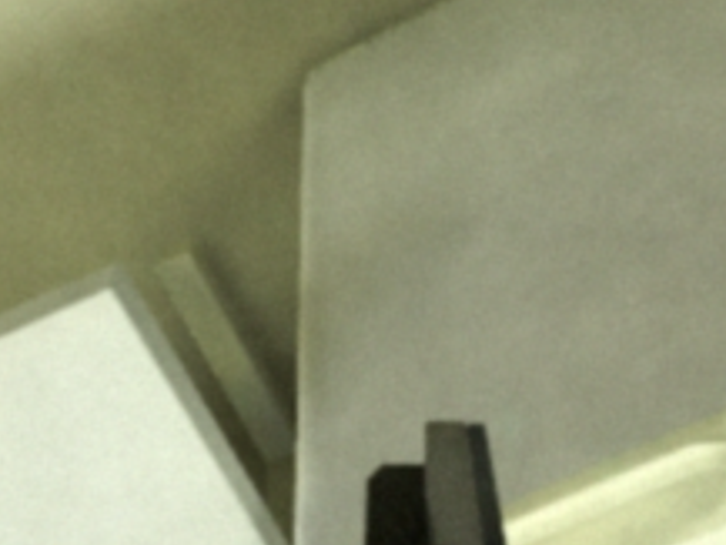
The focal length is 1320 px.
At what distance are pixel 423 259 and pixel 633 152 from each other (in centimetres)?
12.7

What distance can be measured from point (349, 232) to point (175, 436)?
0.28 metres

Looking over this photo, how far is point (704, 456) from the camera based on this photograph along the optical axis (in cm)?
46.9

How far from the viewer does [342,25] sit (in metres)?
1.24

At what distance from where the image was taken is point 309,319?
735mm

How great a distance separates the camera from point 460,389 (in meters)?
0.58

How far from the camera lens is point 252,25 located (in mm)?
1232

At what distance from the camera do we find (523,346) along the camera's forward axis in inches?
23.13

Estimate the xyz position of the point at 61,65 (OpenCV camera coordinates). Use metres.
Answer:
(-0.275, -0.188, 1.239)

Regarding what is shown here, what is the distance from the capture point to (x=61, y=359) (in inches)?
21.76

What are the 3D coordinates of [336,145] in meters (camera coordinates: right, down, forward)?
(-0.019, -0.093, 0.989)

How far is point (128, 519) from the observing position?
23.02 inches

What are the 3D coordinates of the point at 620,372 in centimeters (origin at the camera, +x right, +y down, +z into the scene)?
(10.4, 4.1, 53.0)

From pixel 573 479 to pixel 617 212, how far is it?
21.7cm

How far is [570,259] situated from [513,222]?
76mm

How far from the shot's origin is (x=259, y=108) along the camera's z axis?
1262mm
